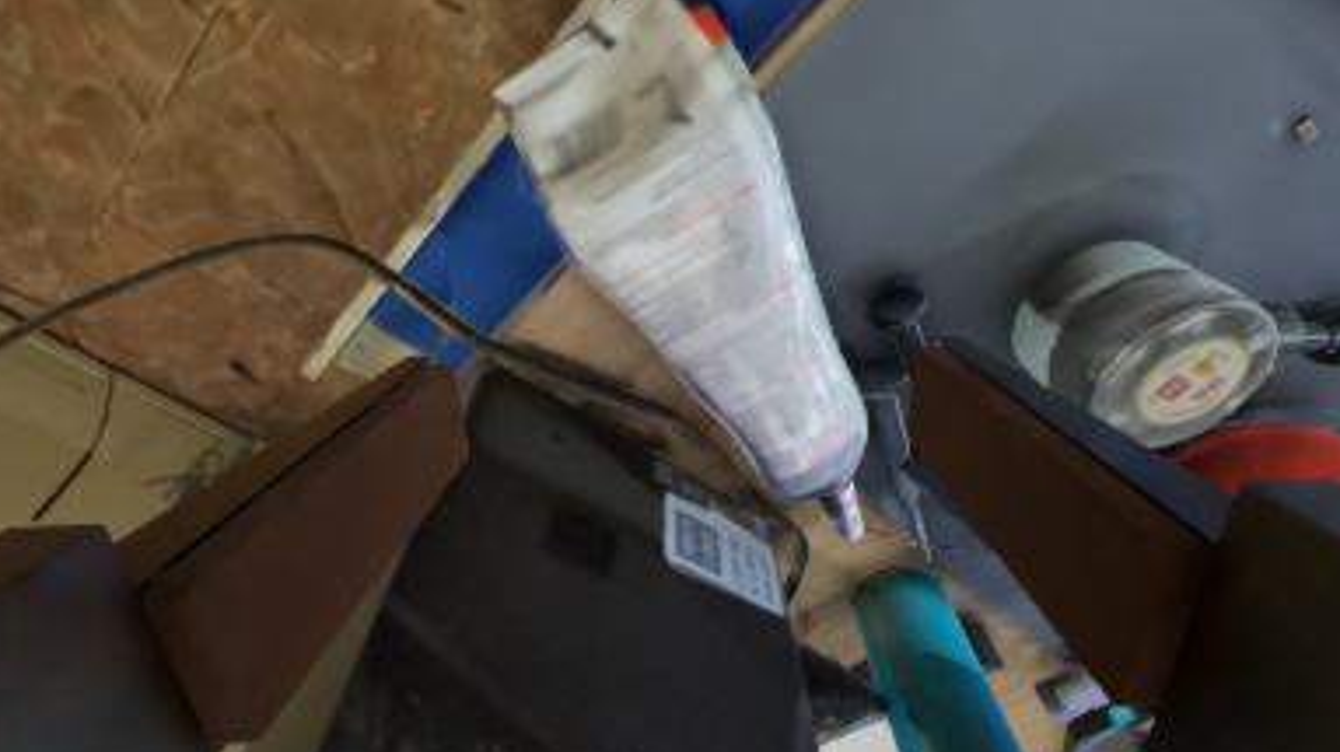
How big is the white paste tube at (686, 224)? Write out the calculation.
True size ~ 14.8 cm
Opposite edges: (585, 21), (822, 496)
Apparent size = sqrt((822 - 585)**2 + (496 - 21)**2) = 531 px
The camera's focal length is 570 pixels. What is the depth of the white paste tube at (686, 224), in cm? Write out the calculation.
Distance = focal length * true size / apparent size = 570 * 14.8 / 531 = 15.9 cm
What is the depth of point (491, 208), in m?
0.24
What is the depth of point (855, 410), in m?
0.17
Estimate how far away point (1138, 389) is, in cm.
14.9
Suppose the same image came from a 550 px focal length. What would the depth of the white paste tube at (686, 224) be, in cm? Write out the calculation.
Distance = focal length * true size / apparent size = 550 * 14.8 / 531 = 15.3 cm
